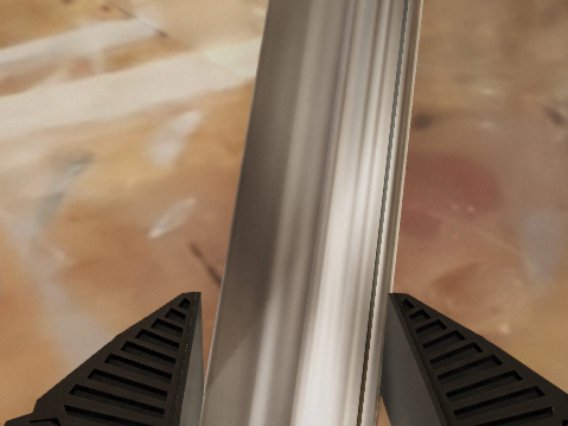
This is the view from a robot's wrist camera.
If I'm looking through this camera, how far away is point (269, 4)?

Around 6.8 inches

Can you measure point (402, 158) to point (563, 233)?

Around 3.7 inches

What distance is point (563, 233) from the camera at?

Around 8.8 inches

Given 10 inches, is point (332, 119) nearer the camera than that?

Yes

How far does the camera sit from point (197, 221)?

Around 8.3 inches

